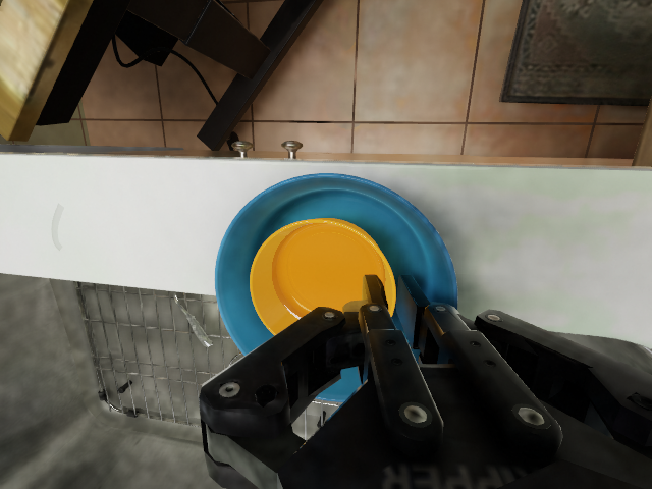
### Estimate the distance between the camera and the sink bottom grid @ x=104, y=395.
58.3 cm

### The fork @ x=204, y=336 is how far from the camera?
49.0 cm

### So how far away from us is point x=306, y=113 in this picture?
104.5 cm

